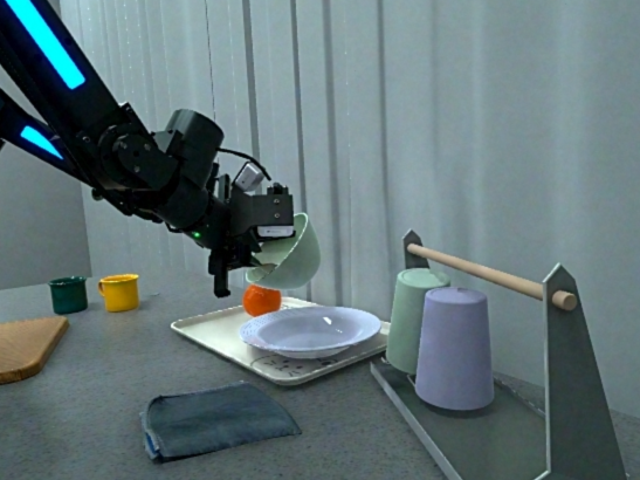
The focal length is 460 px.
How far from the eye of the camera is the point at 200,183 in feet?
1.627

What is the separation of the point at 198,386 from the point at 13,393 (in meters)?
0.249

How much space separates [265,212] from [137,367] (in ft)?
1.125

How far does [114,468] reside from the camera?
17.19 inches

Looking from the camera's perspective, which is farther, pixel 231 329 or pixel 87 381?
pixel 231 329

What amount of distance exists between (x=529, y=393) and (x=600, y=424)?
204mm

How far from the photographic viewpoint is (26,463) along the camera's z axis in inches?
17.91

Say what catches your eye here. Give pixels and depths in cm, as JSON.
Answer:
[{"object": "dark green mug", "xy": [74, 289], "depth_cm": 102.9}, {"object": "yellow mug", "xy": [117, 299], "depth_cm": 101.5}, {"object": "cup rack", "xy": [534, 445], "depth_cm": 41.2}, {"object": "plate", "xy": [304, 338], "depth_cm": 75.8}, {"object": "purple cup", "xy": [462, 368], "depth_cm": 46.0}]

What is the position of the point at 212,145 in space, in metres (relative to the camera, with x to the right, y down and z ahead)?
(-0.117, -0.103, 0.507)

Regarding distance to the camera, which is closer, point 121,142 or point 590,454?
point 590,454

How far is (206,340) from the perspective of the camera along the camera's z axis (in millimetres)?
791

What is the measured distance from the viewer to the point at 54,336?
811 mm

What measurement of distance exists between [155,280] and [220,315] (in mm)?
537

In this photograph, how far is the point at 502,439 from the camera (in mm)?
424

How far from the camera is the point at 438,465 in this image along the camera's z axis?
413 millimetres

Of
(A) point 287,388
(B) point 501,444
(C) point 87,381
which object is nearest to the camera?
(B) point 501,444

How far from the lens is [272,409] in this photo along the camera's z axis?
0.511 m

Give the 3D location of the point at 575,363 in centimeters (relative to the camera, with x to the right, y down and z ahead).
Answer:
(18.9, 9.1, 33.3)
